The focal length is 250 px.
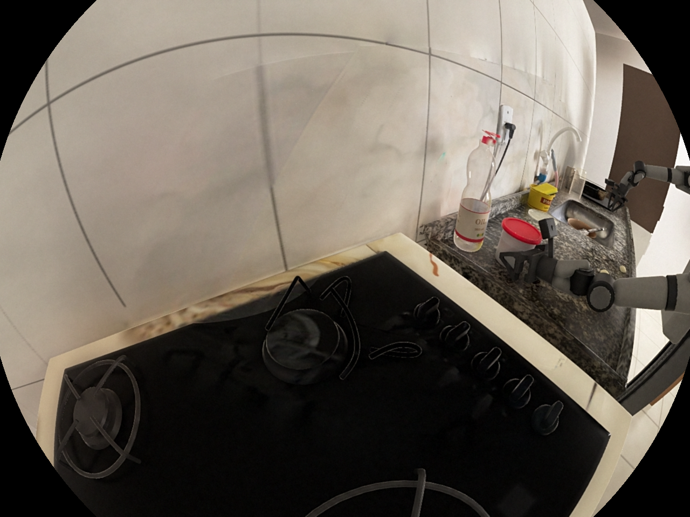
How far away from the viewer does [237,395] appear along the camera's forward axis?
238 mm

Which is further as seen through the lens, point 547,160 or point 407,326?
point 547,160

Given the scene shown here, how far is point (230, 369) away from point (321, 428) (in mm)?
136

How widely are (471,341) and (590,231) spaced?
3.858 ft

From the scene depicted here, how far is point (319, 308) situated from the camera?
13.98 inches

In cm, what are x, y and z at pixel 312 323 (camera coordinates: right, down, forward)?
(-4.1, 8.1, 29.8)

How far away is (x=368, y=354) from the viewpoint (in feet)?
0.943

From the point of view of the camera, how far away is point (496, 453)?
164 millimetres

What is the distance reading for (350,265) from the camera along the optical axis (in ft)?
1.435

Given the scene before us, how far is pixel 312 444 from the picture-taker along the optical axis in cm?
19.6

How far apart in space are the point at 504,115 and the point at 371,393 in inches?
30.83

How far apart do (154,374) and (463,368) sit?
16.09 inches

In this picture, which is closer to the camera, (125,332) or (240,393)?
(240,393)

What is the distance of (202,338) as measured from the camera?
0.304m

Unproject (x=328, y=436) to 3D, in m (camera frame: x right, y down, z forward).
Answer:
(-0.017, 0.179, 0.204)

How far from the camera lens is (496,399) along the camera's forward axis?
0.709 ft

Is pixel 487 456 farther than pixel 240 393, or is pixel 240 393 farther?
pixel 240 393
